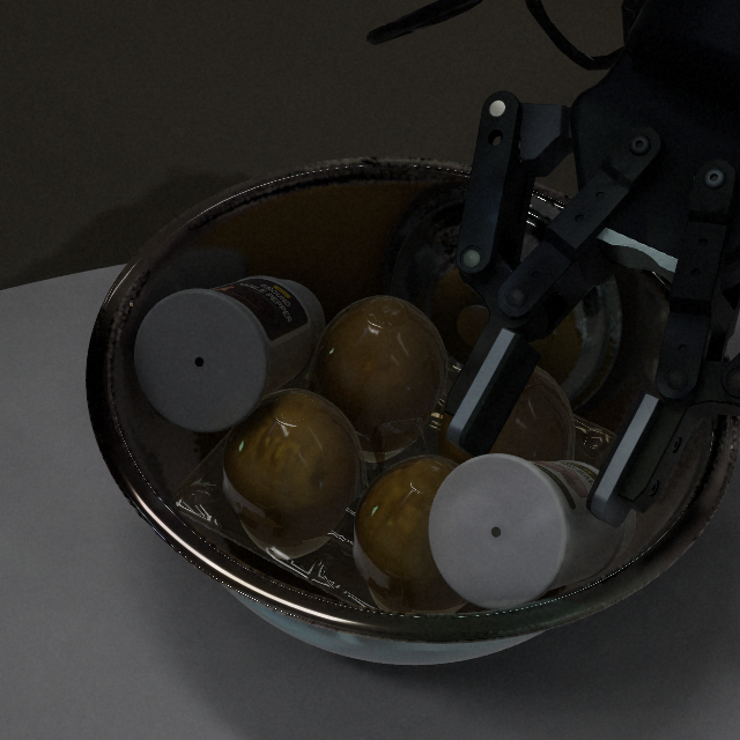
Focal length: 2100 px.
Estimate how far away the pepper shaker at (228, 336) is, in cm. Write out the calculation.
Physical size: about 4.2 cm
Opposite edges: (218, 286), (245, 418)
Size in pixels = sqrt((245 - 218)^2 + (418 - 286)^2) = 135 px
Depth = focal length * physical size / size in pixels = 2100 * 4.2 / 135 = 65.3 cm
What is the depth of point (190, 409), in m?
0.644
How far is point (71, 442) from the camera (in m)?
0.714
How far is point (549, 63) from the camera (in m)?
2.048
